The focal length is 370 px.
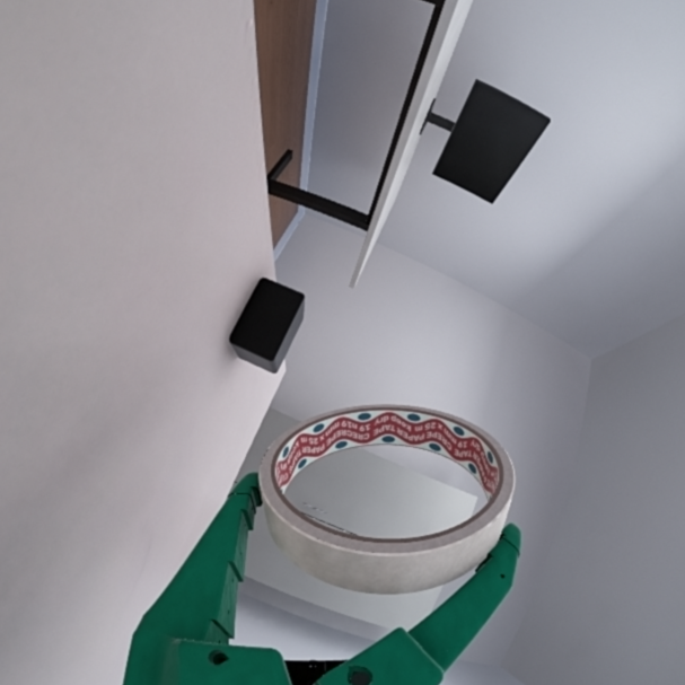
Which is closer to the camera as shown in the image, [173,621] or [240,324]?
[173,621]

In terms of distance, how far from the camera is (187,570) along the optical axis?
0.09 meters

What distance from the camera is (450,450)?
15.3cm

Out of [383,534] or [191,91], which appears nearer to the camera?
[191,91]

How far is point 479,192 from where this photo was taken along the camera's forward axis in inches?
67.37

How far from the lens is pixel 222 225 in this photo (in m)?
0.14

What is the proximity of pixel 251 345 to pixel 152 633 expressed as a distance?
159 mm

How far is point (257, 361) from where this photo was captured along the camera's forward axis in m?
0.22

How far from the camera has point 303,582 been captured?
64.63 inches

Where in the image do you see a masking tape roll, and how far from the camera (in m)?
[413, 563], 0.083 m

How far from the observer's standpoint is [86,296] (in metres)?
0.07

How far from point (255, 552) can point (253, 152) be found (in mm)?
1964

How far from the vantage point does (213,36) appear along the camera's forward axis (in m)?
0.07

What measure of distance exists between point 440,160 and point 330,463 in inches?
65.11

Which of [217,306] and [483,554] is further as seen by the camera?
[217,306]

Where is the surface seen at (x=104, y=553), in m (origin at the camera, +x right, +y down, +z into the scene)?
(-0.111, 0.098, 0.128)

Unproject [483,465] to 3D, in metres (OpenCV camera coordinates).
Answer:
(0.056, 0.047, 0.133)

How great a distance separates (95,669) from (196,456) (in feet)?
0.61

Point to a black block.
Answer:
(271,335)
